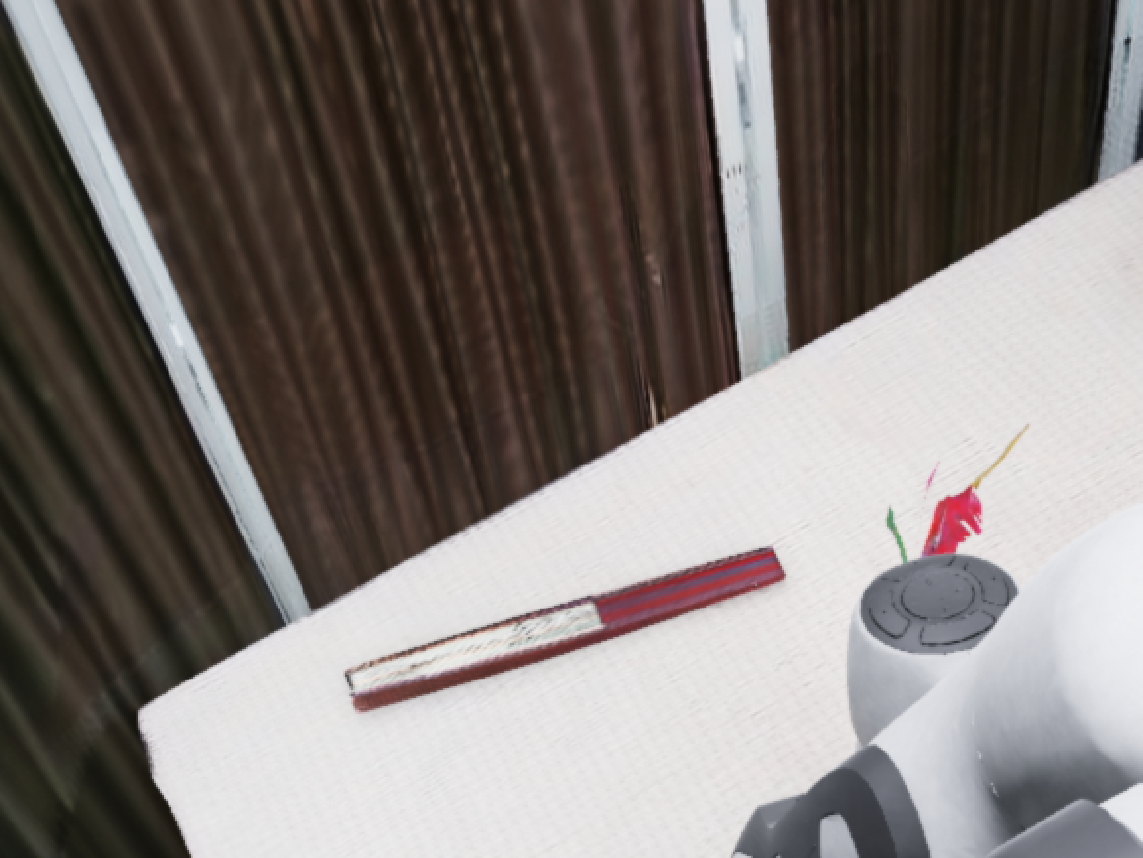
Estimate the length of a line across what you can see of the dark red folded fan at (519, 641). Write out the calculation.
True size ~ 32.2 cm
Endpoints: (351, 691), (781, 564)
Size in pixels = sqrt((781 - 351)**2 + (691 - 564)**2) = 448 px
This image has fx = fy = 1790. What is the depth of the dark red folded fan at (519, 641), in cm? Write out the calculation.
Distance = focal length * true size / size in pixels = 1790 * 32.2 / 448 = 128.7 cm
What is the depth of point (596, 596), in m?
1.304
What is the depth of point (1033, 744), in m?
0.510
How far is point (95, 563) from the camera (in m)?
1.325
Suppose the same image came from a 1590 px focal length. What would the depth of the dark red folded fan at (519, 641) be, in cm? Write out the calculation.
Distance = focal length * true size / size in pixels = 1590 * 32.2 / 448 = 114.3 cm
